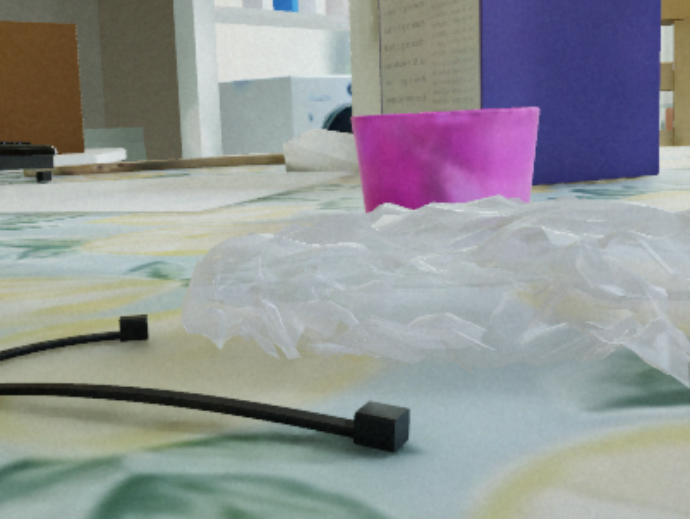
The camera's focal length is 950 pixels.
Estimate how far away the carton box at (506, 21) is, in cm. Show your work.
Real span ≈ 13.0 cm
Endpoints: (379, 21), (660, 21)
Apparent span = 660 − 379 = 281 px
Distance from the camera = focal length × real span ÷ apparent span = 950 × 13.0 ÷ 281 = 44.0 cm
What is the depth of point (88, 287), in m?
0.215
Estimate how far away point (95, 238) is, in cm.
31.2
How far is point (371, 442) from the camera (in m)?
0.101
